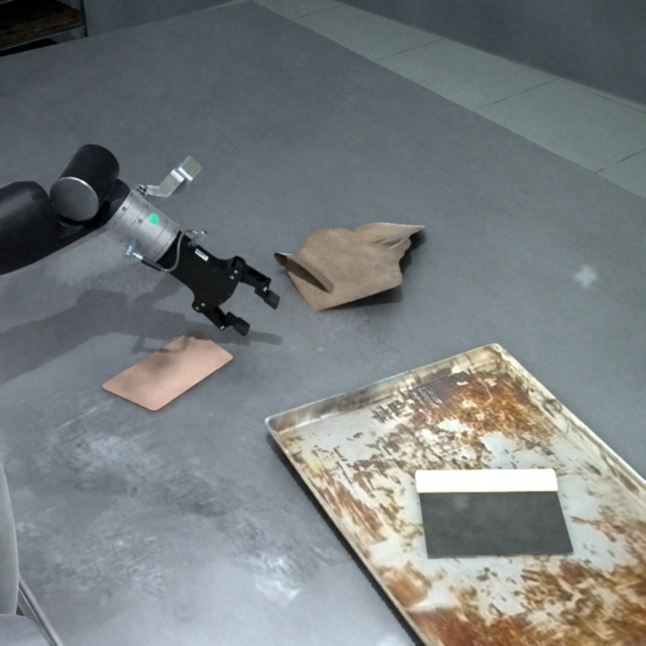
(1) Any idea how far the pinkish-brown scraper at pixel (156, 390) is from the spot at pixel (630, 607)? (in feet) Tell me briefly.
Solution: 2 ft
(2) The bench scraper at pixel (481, 528) or the pinkish-brown scraper at pixel (156, 390), which one's closer? Tell me briefly.
Solution: The bench scraper is in front.
(3) What distance is the spot at pixel (484, 463) from the camera at? (in feet) Tell me briefly.
Solution: Approximately 4 ft.
(4) quick check: the spot at pixel (100, 113) or the spot at pixel (161, 251) closer to cam? Tell me briefly.
Solution: Should be the spot at pixel (161, 251).
(5) Where along the depth axis is the spot at pixel (575, 299), counting from the camera? (in feet) Tell me briefly.
Solution: Close to 5 ft.
(6) What distance is there between the spot at pixel (484, 463) and the spot at pixel (474, 218)? (in feet) Tell me briefly.
Solution: It comes to 2 ft.
